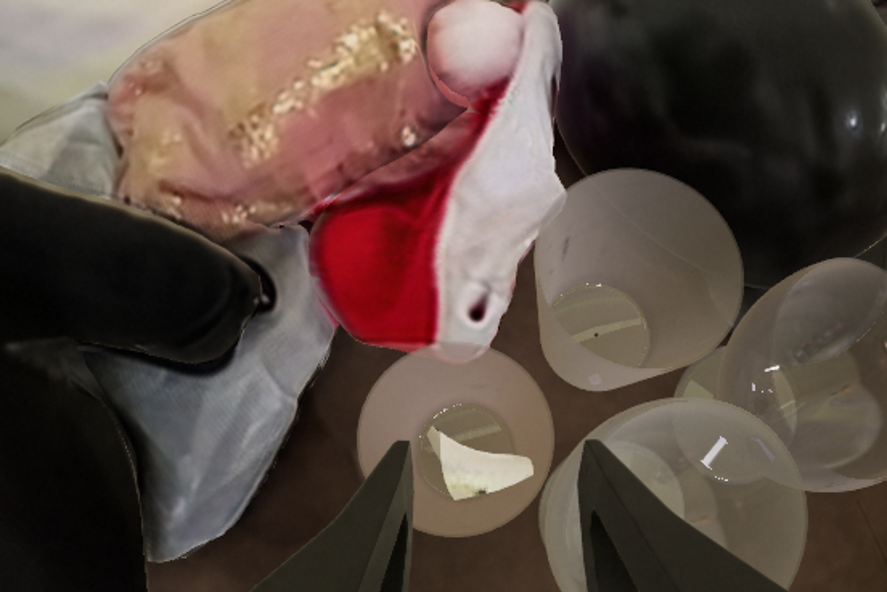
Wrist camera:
In which lateral direction, left or right, does the clear cup near 658,251 sit relative to the gripper?
=> right
Work out how much the end effector should move sideways and vertically to point at the surface at 558,166.
=> right 41 mm, up 3 mm
If the end effector wanted to touch the surface at 230,563, how should it shift along each of its own axes?
=> left 118 mm, down 136 mm, forward 58 mm
Along the tool's pointing axis, how far past the tip is the clear cup near 658,251?
=> around 121 mm
Suppose you drive the end effector forward by 400 mm. Would you still come up short of the surface at 558,166?
=> no
